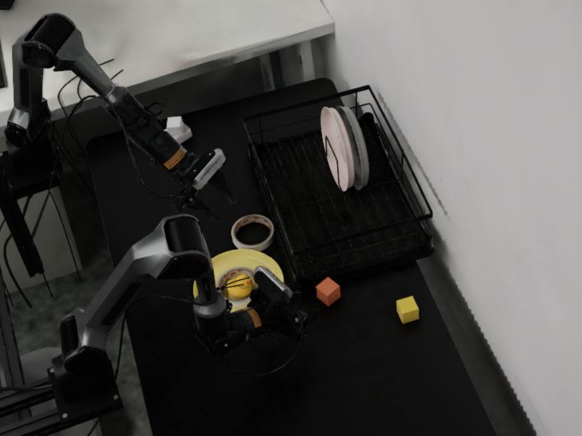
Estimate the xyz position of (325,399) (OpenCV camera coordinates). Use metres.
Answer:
(0.065, 0.341, 2.140)

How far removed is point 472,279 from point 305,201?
41.1cm

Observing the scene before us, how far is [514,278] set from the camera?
6.580ft

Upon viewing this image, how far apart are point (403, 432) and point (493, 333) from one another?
0.301 meters

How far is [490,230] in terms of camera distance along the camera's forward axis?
2.053 meters

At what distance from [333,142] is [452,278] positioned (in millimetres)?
392

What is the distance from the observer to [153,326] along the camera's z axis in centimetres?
228.8

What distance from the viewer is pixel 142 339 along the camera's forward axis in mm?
2271

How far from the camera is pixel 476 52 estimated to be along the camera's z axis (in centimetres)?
183.6

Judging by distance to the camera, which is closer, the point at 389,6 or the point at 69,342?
the point at 69,342

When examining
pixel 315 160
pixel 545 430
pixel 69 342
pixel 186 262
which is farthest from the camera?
pixel 315 160

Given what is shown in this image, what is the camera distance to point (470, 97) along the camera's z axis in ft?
6.341

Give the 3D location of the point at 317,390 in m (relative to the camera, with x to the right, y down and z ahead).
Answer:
(0.049, 0.326, 2.155)

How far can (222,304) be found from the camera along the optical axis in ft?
6.503

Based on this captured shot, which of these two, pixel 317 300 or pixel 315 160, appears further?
pixel 315 160

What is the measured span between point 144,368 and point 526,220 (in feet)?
2.681

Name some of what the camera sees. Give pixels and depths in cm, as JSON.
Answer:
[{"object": "yellow cube", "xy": [409, 306], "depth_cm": 221.6}, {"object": "orange cube", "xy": [330, 290], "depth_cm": 226.0}, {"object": "black dish rack", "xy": [279, 222], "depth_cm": 233.2}]

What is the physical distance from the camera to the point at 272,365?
7.217 feet
